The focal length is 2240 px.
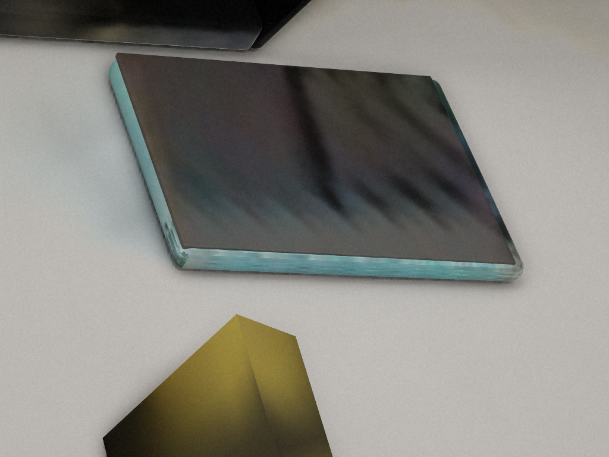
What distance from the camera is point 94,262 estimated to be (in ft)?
1.91

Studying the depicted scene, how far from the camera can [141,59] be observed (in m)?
0.62

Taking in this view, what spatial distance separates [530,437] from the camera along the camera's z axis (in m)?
0.61

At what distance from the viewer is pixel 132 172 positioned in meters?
0.61

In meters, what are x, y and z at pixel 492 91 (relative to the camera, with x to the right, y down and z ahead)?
(0.058, -0.042, 0.690)

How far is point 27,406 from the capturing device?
54.6 cm

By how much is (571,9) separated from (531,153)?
7.4cm

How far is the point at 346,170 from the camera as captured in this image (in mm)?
628

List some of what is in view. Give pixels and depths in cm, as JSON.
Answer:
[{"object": "phone", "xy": [383, 195], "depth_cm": 62.8}]

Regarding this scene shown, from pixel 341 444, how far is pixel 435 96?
12.9cm

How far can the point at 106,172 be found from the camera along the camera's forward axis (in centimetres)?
60.3

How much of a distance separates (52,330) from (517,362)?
13.8 centimetres

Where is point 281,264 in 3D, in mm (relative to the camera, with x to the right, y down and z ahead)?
(-6, 10, 600)

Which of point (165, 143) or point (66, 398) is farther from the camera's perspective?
point (165, 143)

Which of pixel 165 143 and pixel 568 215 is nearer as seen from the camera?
pixel 165 143

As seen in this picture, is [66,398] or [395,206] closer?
[66,398]

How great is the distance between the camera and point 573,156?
688 millimetres

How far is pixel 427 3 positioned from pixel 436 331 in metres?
0.13
